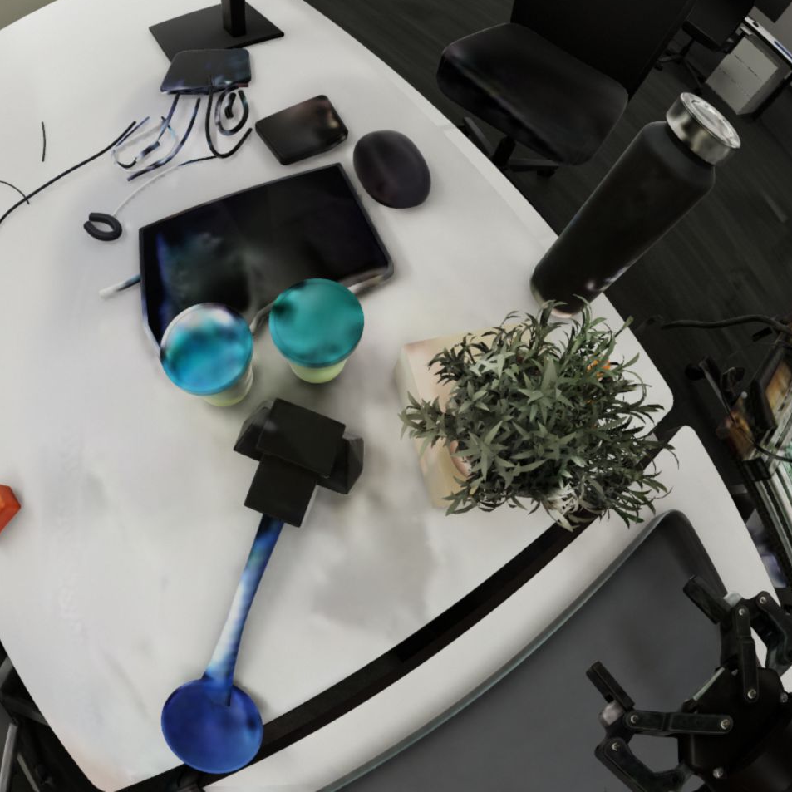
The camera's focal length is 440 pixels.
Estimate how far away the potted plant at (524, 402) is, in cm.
23.1
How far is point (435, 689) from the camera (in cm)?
31.6
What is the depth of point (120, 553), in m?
0.307
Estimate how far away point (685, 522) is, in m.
0.384
